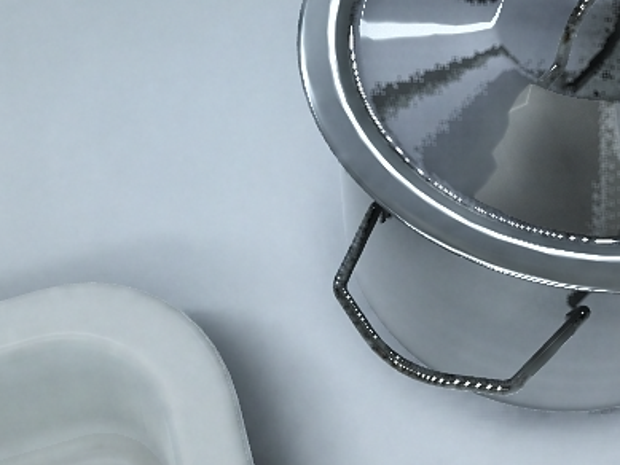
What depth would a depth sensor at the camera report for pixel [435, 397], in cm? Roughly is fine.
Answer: roughly 21 cm
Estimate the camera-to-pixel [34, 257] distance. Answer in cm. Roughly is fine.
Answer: roughly 23 cm
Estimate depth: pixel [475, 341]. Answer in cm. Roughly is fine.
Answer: roughly 18 cm
